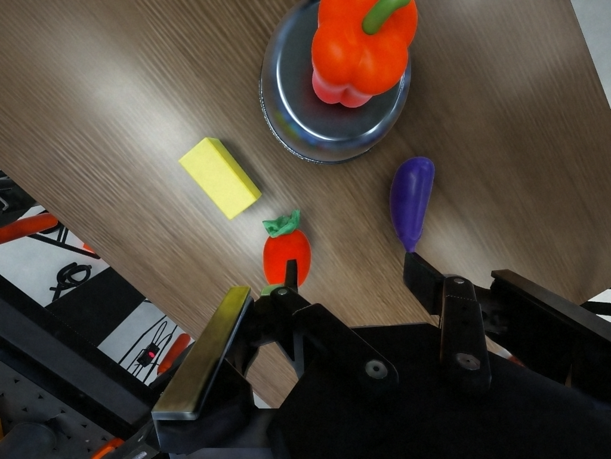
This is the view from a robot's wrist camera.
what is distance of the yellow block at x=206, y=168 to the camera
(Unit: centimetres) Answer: 19 cm.
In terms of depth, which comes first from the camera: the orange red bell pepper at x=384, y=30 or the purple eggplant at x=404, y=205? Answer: The orange red bell pepper.
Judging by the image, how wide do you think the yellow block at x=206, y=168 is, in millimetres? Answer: 37 mm.
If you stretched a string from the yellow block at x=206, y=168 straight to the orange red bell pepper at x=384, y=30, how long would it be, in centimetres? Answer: 15 cm.
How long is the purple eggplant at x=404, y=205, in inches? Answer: 3 in.
